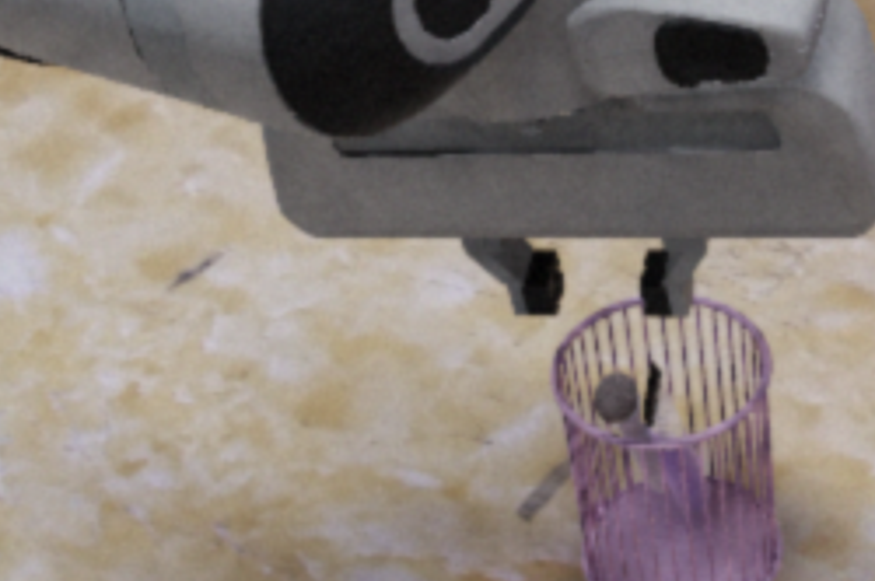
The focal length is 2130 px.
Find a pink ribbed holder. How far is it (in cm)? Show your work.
Location: (743, 551)
Endpoints: (570, 467), (772, 455)
Size in pixels = sqrt((772 - 570)^2 + (467 - 455)^2) = 202 px
Real size ≈ 7.3 cm
Distance from the camera = focal length * real size / size in pixels = 2130 * 7.3 / 202 = 77.0 cm
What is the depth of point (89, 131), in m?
1.11
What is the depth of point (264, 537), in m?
0.87
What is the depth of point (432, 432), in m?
0.90
